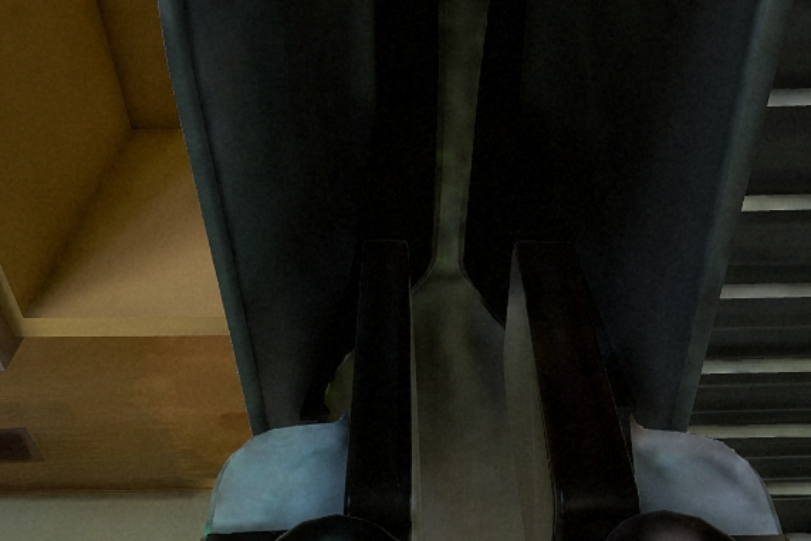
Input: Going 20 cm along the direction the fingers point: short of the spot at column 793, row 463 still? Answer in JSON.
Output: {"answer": false}
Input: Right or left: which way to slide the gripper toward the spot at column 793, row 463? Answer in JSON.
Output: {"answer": "right"}
